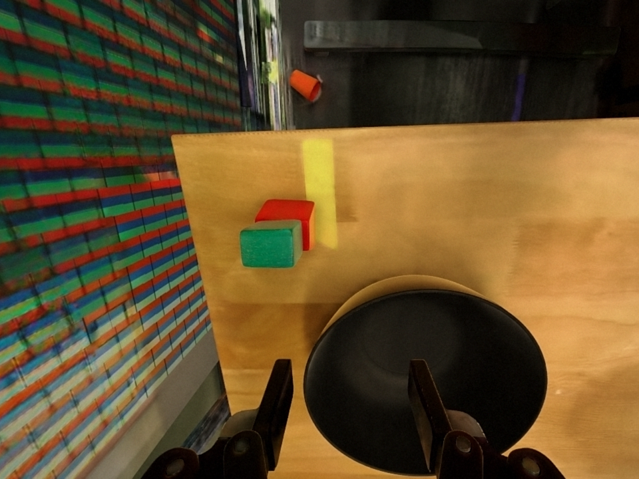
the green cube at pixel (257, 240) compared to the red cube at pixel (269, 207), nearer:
green cube
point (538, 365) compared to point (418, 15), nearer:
point (538, 365)
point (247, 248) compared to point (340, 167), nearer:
point (247, 248)
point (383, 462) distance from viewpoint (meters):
0.225
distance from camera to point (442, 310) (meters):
0.236
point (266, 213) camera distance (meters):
0.210
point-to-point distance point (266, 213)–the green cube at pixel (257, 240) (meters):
0.041
